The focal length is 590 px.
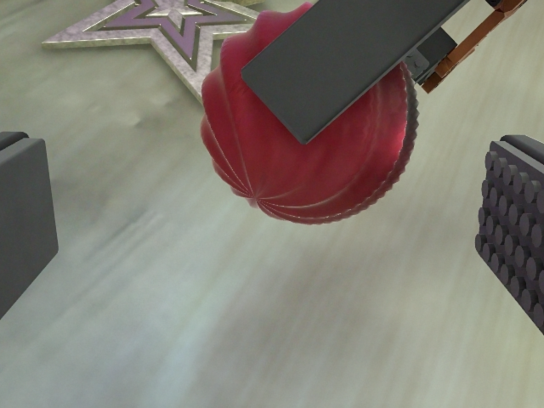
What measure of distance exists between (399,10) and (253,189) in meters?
0.055

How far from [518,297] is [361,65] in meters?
0.064

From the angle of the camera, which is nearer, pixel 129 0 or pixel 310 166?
pixel 310 166

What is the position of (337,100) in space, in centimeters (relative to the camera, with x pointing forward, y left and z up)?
(12.8, -1.4, 2.3)

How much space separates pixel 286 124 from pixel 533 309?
0.069m

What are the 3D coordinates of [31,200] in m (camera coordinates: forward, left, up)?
(0.091, 0.037, 0.001)

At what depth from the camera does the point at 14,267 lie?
0.280 ft

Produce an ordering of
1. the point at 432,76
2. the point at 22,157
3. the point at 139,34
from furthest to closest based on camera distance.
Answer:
the point at 139,34, the point at 432,76, the point at 22,157

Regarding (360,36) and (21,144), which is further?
(360,36)

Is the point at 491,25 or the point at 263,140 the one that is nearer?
the point at 263,140

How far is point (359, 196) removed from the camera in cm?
15.1

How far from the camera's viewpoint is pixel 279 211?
154 mm

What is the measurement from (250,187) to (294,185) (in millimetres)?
13

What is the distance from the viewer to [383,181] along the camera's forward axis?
151mm

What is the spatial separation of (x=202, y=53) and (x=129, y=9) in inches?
2.18

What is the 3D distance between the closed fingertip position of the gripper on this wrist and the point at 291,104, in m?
0.025

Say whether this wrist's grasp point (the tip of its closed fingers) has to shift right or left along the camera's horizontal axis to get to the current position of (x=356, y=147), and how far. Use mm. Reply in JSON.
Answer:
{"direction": "right", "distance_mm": 21}

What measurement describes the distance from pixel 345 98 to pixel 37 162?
0.065 metres

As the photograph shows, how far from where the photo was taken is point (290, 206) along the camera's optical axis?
5.91 inches

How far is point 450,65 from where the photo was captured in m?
0.204

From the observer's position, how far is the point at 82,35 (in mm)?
327

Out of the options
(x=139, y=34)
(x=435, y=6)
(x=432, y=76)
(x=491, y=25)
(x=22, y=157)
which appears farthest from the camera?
(x=139, y=34)

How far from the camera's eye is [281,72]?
0.129 metres

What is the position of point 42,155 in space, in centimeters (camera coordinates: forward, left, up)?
(9.5, 3.7, 0.8)

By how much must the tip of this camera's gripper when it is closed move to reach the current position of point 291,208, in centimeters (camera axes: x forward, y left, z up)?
(4.2, -0.6, -0.6)

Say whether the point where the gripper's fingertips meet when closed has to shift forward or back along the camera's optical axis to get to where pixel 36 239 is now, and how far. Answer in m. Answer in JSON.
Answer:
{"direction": "back", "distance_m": 0.018}

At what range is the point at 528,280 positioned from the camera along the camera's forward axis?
8.2cm
